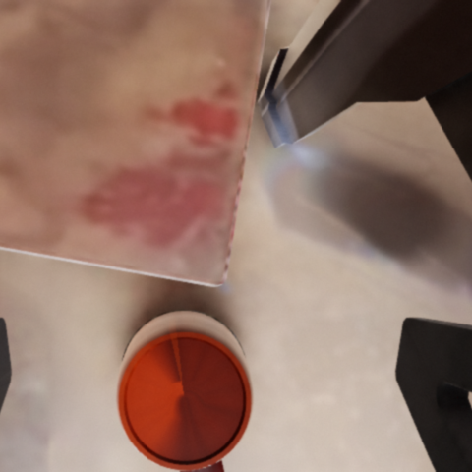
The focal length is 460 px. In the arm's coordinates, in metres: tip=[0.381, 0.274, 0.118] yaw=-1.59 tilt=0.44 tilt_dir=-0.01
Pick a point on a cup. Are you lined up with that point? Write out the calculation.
Cup: pixel (171, 401)
Where the gripper would land: (193, 326)
Offset right in the image ~ -0.008 m
Offset up in the image ~ -0.027 m
Image right, in the arm's axes = (cos(yaw), sin(yaw)) = (cos(-1.59), sin(-1.59)) = (-0.019, -1.000)
Image up, in the arm's axes = (-sin(yaw), cos(yaw)) = (1.000, -0.019)
Move = offset right * image right + offset up * image up = -0.008 * (-0.019, -1.000) + (-0.027) * (1.000, -0.019) = (-0.027, 0.009) m
Goal = tip + move = (0.381, 0.274) + (-0.027, 0.009) = (0.354, 0.283) m
Distance to move = sqrt((-0.027)**2 + 0.009**2) = 0.028 m
Lined up (within 0.02 m)? 0.028 >= 0.02, so no
